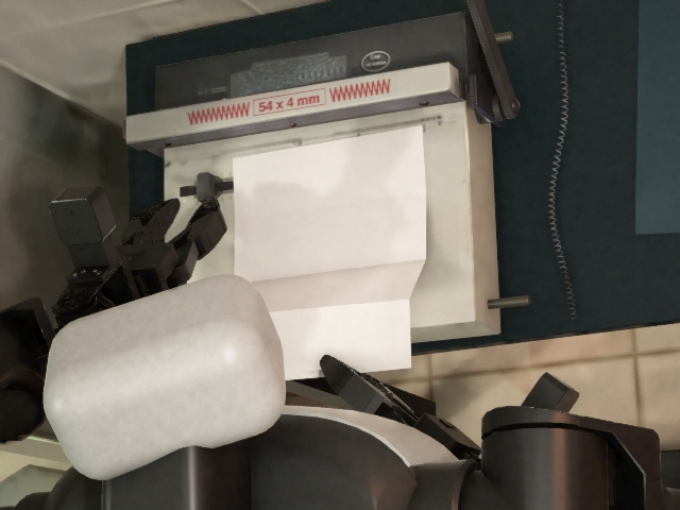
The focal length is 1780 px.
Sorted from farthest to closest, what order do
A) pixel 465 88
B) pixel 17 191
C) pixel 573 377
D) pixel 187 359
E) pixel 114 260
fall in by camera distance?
pixel 573 377
pixel 17 191
pixel 465 88
pixel 114 260
pixel 187 359

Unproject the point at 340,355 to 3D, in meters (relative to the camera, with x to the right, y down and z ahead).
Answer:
(0.001, 0.097, 1.715)

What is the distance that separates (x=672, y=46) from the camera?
5.901 feet

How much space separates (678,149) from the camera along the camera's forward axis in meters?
1.773

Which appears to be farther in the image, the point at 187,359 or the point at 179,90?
the point at 179,90

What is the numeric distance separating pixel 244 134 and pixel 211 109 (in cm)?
6.4

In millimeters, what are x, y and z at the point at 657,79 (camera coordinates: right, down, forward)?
(321, -178, 1798)

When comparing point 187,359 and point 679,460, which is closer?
point 187,359

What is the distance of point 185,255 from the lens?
1.727 metres

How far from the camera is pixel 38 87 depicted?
224.0 centimetres

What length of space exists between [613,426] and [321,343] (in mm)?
558

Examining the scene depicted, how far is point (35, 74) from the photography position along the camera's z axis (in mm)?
2205

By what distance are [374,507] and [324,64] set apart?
2.447ft

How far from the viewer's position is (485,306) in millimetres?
1765

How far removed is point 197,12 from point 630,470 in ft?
3.220

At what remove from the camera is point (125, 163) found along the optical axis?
2419 mm

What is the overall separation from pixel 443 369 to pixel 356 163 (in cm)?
88.9

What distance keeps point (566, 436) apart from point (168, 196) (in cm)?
81.2

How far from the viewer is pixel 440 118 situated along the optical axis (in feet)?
5.882

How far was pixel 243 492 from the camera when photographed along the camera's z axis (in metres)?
1.213

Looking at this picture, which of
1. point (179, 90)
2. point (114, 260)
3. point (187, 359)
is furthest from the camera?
point (179, 90)

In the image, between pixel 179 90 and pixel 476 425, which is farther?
pixel 476 425

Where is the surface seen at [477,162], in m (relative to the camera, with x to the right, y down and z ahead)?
(0.139, -0.094, 1.797)
